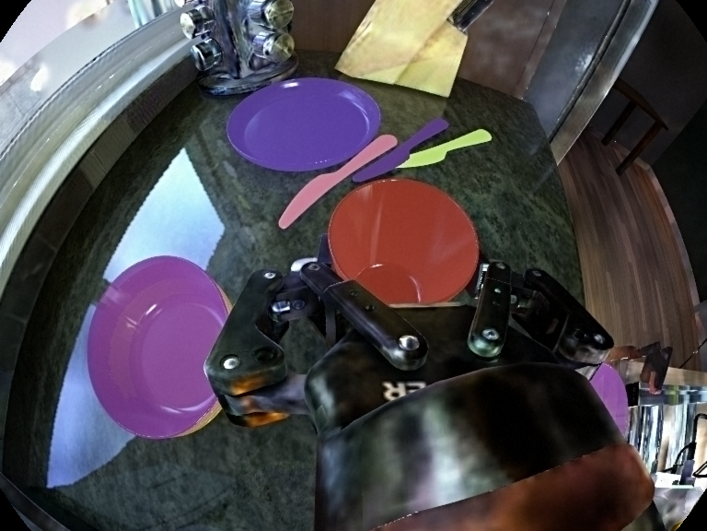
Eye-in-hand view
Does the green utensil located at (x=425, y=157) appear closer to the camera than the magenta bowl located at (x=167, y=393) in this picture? Nope.
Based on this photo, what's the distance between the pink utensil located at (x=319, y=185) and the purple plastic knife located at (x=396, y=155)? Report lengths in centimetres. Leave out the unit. 9.5
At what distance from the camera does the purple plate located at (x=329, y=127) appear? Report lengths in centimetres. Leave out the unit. 32.2
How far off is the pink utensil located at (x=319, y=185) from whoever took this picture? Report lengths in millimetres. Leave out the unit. 274
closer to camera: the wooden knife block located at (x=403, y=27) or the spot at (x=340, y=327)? spot at (x=340, y=327)
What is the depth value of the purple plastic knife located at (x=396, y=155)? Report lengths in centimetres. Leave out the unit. 30.0
